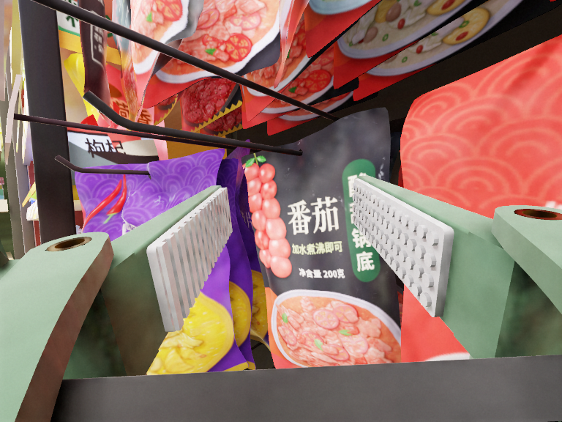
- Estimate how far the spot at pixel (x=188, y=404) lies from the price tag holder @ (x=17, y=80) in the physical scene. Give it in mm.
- 267 mm
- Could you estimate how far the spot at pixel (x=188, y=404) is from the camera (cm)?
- 2.0 cm
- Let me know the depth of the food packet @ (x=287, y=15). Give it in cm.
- 15.4 cm
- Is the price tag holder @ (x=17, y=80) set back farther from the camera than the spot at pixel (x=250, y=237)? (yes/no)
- No
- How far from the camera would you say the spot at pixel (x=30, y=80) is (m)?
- 0.289 m
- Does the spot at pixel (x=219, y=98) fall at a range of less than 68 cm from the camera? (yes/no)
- Yes
